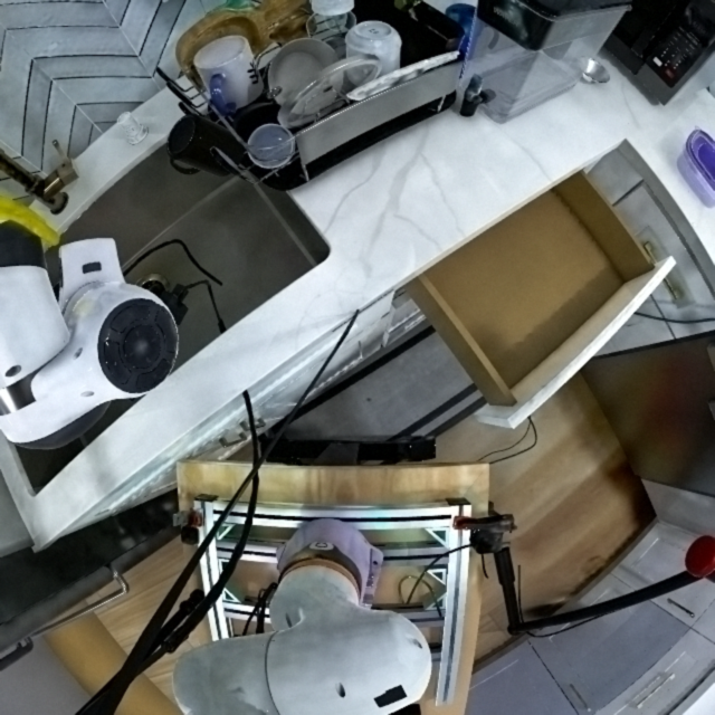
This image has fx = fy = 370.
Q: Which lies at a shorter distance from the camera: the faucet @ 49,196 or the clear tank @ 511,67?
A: The clear tank.
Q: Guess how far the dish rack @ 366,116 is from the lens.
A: About 16.0 inches.
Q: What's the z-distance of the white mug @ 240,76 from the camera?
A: About 15.5 inches.
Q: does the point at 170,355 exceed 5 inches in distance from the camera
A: Yes.
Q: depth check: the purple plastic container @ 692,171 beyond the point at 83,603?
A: No.
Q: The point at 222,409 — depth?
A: About 19.1 inches.
